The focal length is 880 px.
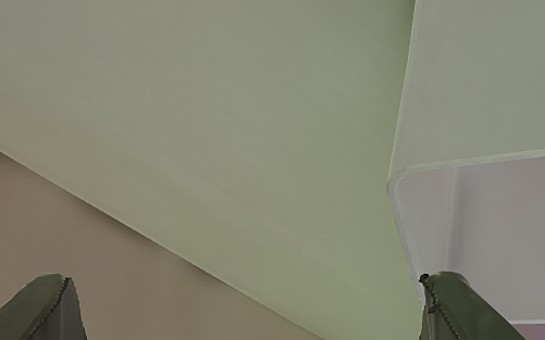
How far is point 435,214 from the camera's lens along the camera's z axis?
24.1 cm

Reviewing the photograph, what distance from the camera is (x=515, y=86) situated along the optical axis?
19.5 cm

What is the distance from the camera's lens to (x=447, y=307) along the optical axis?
108 millimetres

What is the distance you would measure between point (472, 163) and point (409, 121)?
20 millimetres

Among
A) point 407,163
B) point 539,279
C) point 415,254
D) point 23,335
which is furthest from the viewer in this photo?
point 539,279

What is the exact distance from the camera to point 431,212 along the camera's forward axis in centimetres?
23.6

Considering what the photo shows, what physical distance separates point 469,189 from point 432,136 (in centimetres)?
8.7

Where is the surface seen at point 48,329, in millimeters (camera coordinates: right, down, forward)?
(-27, 19, 107)

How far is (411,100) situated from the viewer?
7.99 inches

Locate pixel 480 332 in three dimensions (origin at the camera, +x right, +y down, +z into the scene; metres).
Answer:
(0.024, 0.019, 0.100)

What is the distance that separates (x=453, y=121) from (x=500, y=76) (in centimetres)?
1.6

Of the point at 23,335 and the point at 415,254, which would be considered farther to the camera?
the point at 415,254

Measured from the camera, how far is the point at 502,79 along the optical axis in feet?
0.65

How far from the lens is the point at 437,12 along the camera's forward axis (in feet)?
0.71

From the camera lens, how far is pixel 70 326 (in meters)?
0.12

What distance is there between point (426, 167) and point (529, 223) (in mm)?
85

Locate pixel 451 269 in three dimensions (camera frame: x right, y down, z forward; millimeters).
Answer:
(54, 30, 263)

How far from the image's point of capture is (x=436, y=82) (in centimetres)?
20.3

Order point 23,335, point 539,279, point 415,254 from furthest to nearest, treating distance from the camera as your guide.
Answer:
point 539,279 → point 415,254 → point 23,335

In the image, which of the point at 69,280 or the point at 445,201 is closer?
the point at 69,280

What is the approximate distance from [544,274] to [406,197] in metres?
0.07

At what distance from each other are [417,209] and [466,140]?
0.03m

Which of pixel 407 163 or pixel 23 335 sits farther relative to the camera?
pixel 407 163
